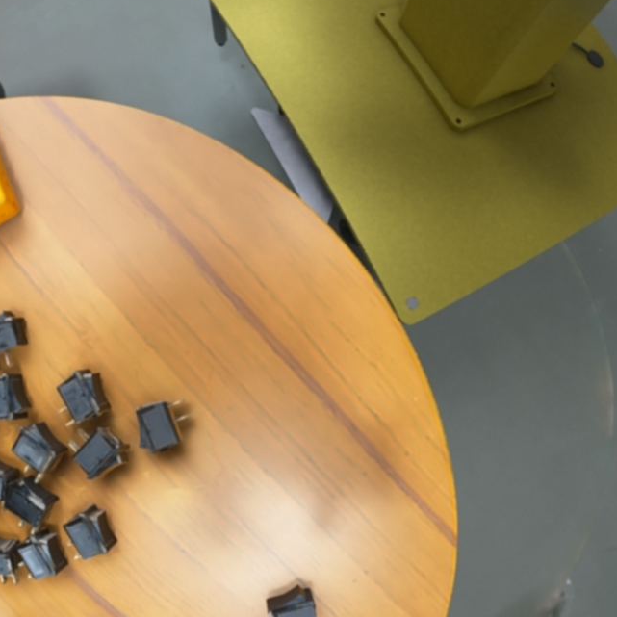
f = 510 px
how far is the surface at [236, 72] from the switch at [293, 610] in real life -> Roughly 85.3 centimetres
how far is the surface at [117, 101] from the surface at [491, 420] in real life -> Roughly 83.9 centimetres
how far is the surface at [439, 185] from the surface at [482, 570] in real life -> Roughly 64.2 centimetres
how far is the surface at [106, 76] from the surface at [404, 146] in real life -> Roughly 59.6 centimetres
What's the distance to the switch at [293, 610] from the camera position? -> Roughly 19.4 centimetres
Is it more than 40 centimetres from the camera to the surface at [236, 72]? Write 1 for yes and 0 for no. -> 1
